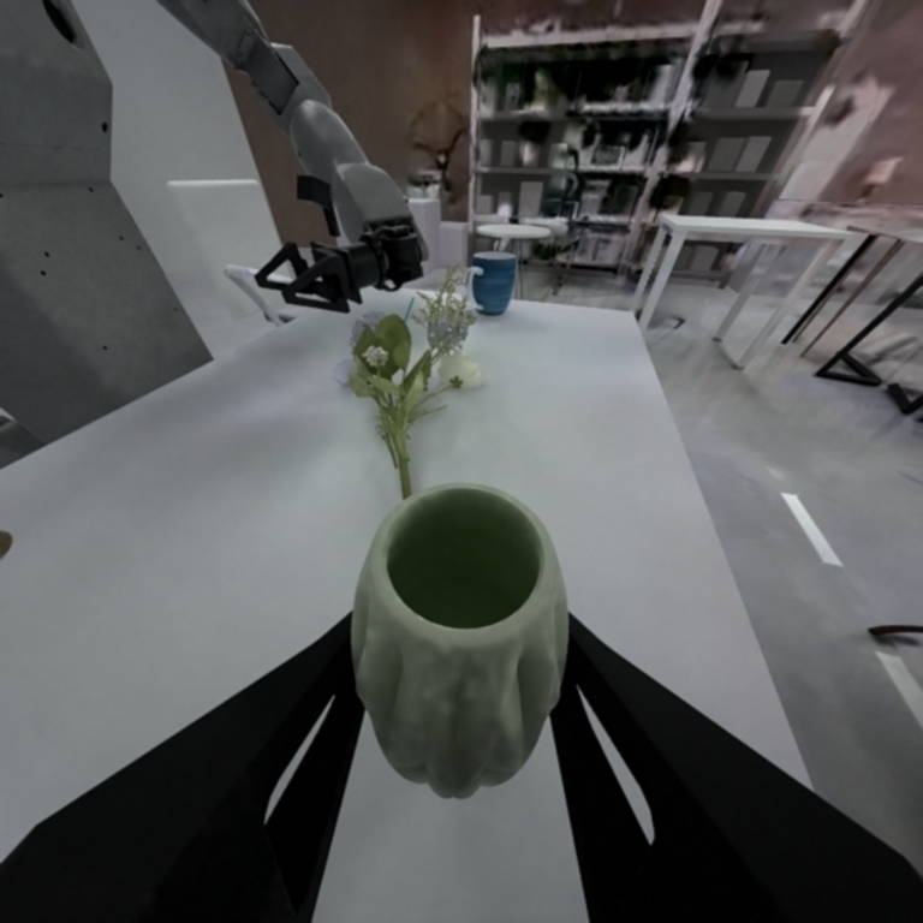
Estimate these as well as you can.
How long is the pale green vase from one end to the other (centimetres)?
6.4 cm
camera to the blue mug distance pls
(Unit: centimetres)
52.7 cm
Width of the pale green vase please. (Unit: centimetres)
4.5 cm
